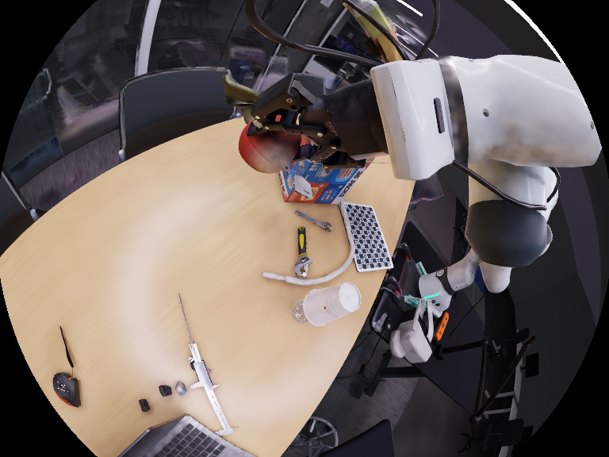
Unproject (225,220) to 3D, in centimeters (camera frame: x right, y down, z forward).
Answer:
(-22.4, -2.1, 57.6)

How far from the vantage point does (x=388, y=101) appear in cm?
8.3

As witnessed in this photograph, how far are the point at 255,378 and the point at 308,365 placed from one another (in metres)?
0.145

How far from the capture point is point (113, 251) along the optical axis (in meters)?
0.374

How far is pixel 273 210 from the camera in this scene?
0.677 m

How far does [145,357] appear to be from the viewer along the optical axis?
1.020 ft

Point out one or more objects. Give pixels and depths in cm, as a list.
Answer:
- red radish (269,152): 23.6 cm
- white cup (342,305): 38.3 cm

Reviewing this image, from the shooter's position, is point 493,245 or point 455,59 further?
point 493,245

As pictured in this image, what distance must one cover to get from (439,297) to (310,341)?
0.593m

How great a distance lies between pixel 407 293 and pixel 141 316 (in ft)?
3.076

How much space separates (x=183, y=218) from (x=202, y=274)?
0.164 meters

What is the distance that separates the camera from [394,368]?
1.462 m

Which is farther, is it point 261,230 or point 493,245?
point 261,230

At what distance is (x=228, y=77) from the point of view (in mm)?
226

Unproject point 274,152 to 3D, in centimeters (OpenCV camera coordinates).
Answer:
(-3.5, -8.9, 23.7)

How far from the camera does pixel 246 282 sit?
52.2 cm

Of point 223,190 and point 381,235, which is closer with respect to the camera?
point 223,190

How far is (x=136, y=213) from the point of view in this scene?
44.6 cm
